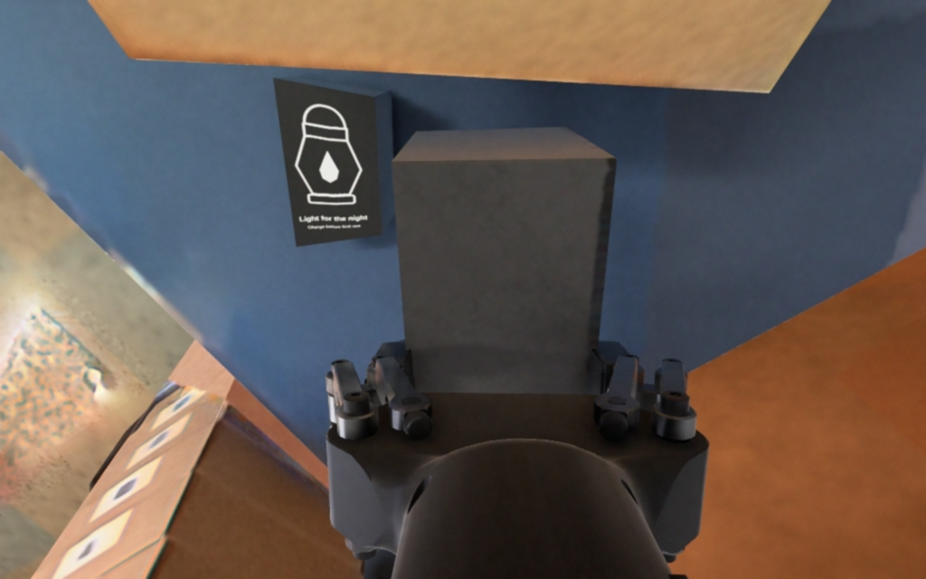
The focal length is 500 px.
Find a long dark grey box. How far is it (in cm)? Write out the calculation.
Position in the image: (504, 202)
Endpoints: (399, 260), (606, 260)
Size in the image = 606 - 399 = 207 px
Real size ≈ 7.2 cm
Depth = focal length · real size / size in the image = 500 · 7.2 / 207 = 17.4 cm
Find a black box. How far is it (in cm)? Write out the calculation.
Position in the image: (339, 175)
Endpoints: (331, 81), (353, 238)
Size in the image = √((353 - 331)² + (238 - 81)²) = 159 px
Real size ≈ 12.0 cm
Depth = focal length · real size / size in the image = 500 · 12.0 / 159 = 37.7 cm
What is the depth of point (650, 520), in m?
0.105
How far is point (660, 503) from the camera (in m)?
0.107
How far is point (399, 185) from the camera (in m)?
0.163
